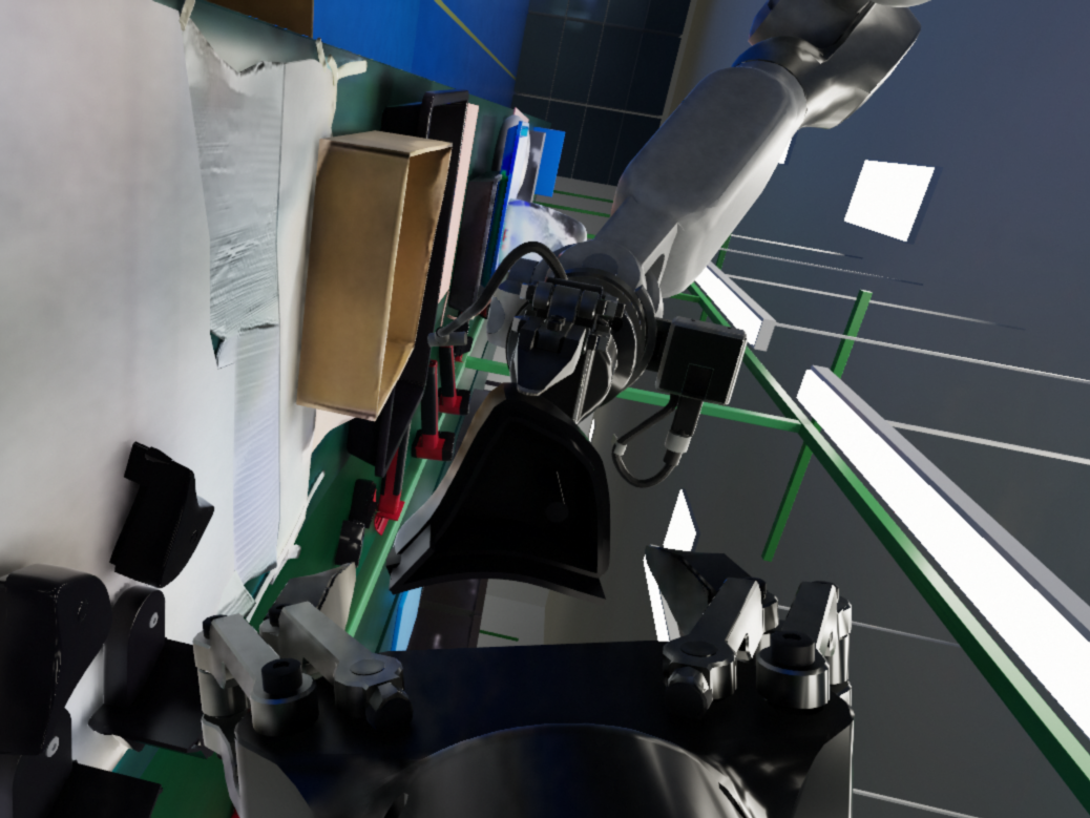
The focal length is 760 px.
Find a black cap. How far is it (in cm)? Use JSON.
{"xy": [184, 518], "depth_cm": 38.4}
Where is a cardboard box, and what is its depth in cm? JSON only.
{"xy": [355, 296], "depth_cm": 61.7}
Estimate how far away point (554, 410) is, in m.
0.228
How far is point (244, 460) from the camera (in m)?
0.564
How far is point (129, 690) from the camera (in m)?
0.403
